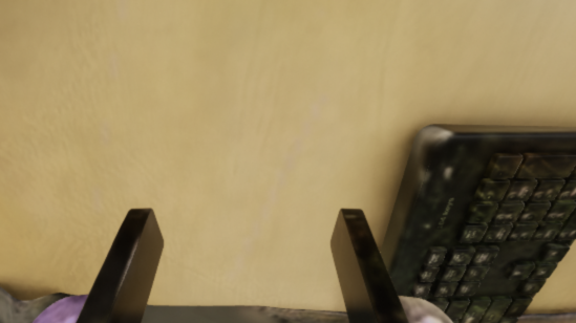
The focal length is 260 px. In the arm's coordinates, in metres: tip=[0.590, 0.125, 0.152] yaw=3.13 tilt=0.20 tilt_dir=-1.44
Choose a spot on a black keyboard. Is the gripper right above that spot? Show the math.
Black keyboard: at (520, 181)
Going straight down, the gripper lands at: (254, 115)
Gap right in the picture: about 0.176 m
Gap up in the picture: about -0.036 m
Picture right, in the arm's axes = (cos(yaw), sin(yaw)) = (cos(3.13), sin(3.13)) = (-1.000, 0.012)
Picture up, in the arm's axes = (-sin(yaw), cos(yaw)) = (-0.012, -1.000)
Move = gap right * picture right + gap up * picture up = 0.176 * (-1.000, 0.012) + (-0.036) * (-0.012, -1.000) = (-0.176, 0.038) m
Goal = tip + move = (0.590, 0.125) + (-0.176, 0.038) = (0.414, 0.163) m
Distance to move = sqrt((-0.176)^2 + 0.038^2) = 0.180 m
Lined up (within 0.02 m)? 0.180 >= 0.02, so no
